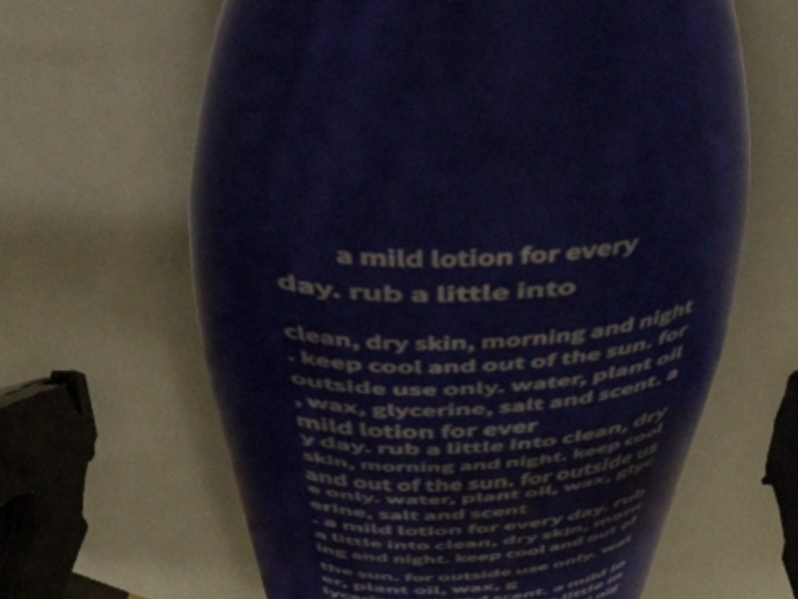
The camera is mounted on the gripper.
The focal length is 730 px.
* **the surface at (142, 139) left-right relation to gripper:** left
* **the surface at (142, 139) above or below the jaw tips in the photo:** above
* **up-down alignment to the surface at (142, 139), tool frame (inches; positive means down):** -1.1
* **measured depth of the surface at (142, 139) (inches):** 3.3
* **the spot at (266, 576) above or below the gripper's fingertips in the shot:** below
